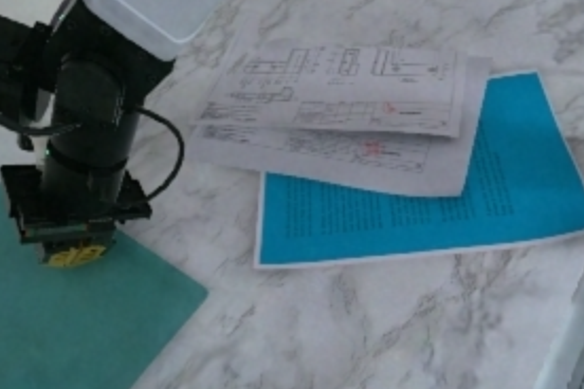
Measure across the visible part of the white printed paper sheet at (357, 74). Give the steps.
Physical span ≈ 29.6 cm
Edge pixels: (218, 68), (465, 80)
Span in the image = sqrt((465 - 218)^2 + (80 - 68)^2) = 247 px
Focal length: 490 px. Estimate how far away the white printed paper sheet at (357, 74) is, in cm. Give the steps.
Distance = focal length * physical span / span in the image = 490 * 29.6 / 247 = 58.7 cm
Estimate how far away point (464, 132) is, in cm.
48.1
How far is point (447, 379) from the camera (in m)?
0.357
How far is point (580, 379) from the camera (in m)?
0.369
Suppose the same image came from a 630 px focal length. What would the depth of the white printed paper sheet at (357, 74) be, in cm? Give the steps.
Distance = focal length * physical span / span in the image = 630 * 29.6 / 247 = 75.5 cm
